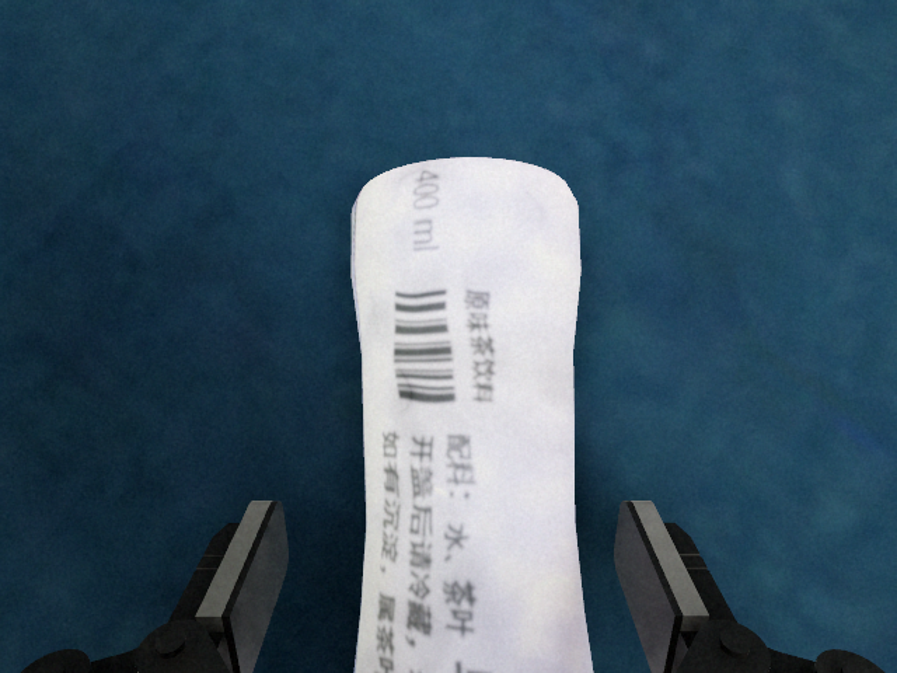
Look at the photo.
<question>In image terms, is the point at <363, 341> left of the end effector? Answer yes or no.</question>
<answer>Yes.</answer>
<question>Can you see if the point at <381, 192> is left of the fingertips? Answer yes or no.</question>
<answer>Yes.</answer>
<question>how far left or right do the fingers have to go to be in line with the point at <568, 300>
Use cm.</question>
<answer>3 centimeters right.</answer>
<question>How much does the wrist need to advance for the fingertips to be even with the point at <381, 192>? Use cm.</question>
<answer>2 centimeters.</answer>
